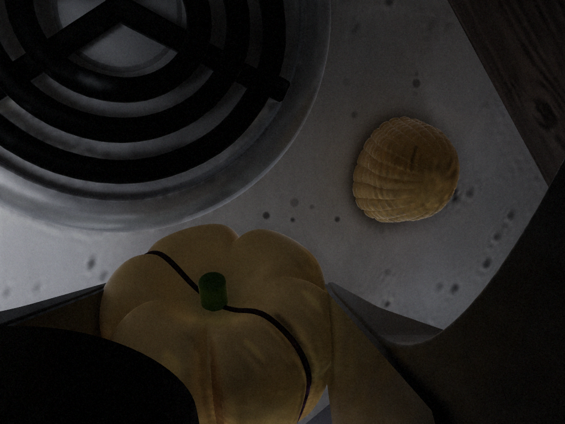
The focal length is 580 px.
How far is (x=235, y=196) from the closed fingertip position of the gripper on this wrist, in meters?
0.05

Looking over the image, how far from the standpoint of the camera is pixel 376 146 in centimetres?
19.4

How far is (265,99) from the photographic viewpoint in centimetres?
17.6

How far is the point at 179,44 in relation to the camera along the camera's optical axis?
173 mm

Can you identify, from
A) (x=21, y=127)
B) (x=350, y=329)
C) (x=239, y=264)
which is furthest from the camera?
(x=21, y=127)

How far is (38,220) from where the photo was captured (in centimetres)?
17.8

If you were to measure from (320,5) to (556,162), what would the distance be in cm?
10.5

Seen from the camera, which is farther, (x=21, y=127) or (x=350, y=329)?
(x=21, y=127)

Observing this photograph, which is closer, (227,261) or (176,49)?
(227,261)

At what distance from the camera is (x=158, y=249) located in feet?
0.44

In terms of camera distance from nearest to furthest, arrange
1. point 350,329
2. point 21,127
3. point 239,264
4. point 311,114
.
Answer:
1. point 350,329
2. point 239,264
3. point 21,127
4. point 311,114

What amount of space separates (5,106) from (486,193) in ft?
0.55

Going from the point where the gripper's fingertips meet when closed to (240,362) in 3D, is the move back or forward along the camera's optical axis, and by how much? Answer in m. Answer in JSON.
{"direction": "back", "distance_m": 0.033}

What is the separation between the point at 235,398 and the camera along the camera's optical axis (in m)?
0.11

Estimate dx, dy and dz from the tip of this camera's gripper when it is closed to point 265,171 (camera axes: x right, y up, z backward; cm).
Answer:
(1.0, 3.4, -4.7)

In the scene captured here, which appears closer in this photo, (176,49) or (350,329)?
(350,329)

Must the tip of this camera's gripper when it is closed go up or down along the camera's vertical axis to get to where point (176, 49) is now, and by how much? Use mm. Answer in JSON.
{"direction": "up", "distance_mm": 69}

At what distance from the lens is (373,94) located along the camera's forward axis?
204 millimetres

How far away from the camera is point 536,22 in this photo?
178mm

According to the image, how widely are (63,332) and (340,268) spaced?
0.632 ft

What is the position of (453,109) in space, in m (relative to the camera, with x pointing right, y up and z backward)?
(0.063, 0.038, -0.213)

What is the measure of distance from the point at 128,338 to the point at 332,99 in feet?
0.39

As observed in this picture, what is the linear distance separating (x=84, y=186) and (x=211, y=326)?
0.08 meters

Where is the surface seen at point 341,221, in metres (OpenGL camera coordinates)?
(0.021, -0.003, -0.206)

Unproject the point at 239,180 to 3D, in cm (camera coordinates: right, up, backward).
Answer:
(-1.4, 1.0, -18.3)

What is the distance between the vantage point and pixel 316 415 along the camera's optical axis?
0.21 m

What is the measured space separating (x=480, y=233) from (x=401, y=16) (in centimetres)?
8.6
